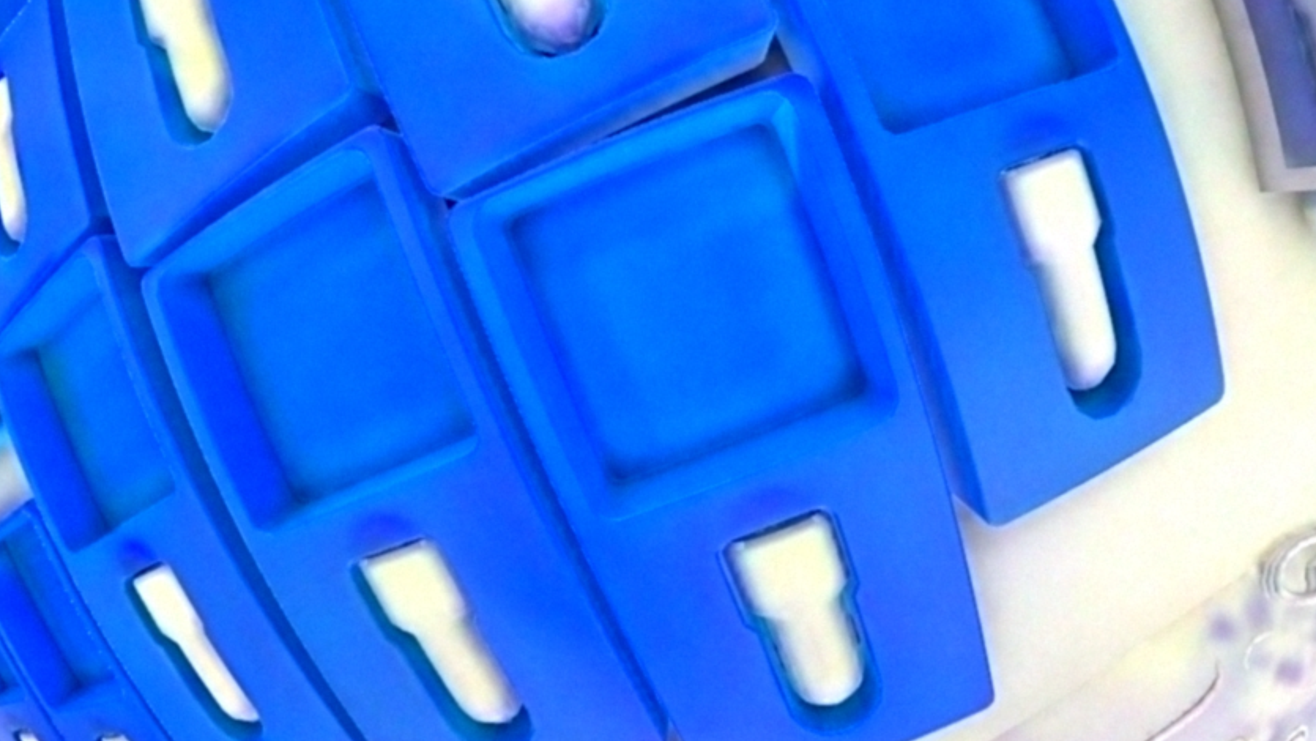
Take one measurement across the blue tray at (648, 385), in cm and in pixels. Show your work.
Actual size ≈ 7.9 cm
Opposite edges: (567, 517), (918, 376)
Size in pixels = √((918 − 567)² + (517 − 376)²) = 378 px
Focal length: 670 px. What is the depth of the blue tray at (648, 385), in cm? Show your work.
Depth = focal length × actual size ÷ size in pixels = 670 × 7.9 ÷ 378 = 14.0 cm
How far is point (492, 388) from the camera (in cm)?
13.5
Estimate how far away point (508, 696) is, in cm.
14.9
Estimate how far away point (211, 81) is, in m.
0.121
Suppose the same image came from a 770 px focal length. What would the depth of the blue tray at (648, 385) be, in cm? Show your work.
Depth = focal length × actual size ÷ size in pixels = 770 × 7.9 ÷ 378 = 16.1 cm
